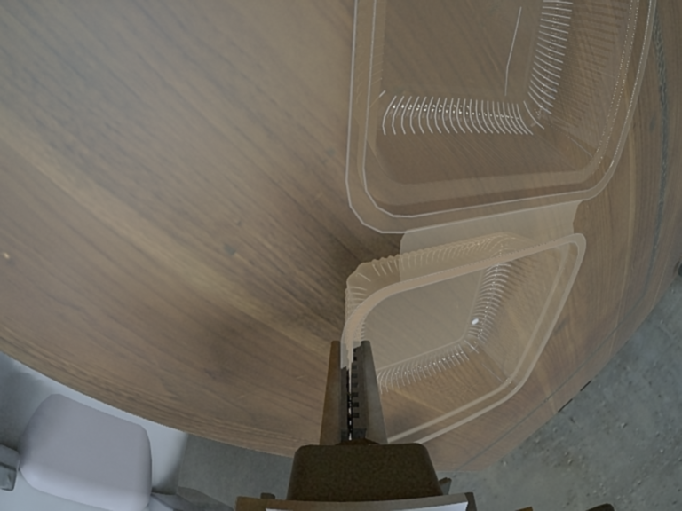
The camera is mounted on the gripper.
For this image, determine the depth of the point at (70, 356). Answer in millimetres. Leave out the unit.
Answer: 133
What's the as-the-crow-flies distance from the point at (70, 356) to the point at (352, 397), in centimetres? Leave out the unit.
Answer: 14.4
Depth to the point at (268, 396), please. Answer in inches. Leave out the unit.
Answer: 7.8
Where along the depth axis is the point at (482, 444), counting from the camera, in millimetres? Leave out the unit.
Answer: 475
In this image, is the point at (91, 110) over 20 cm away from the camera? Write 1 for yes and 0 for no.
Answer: 0
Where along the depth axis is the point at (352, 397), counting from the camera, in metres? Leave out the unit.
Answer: 0.106
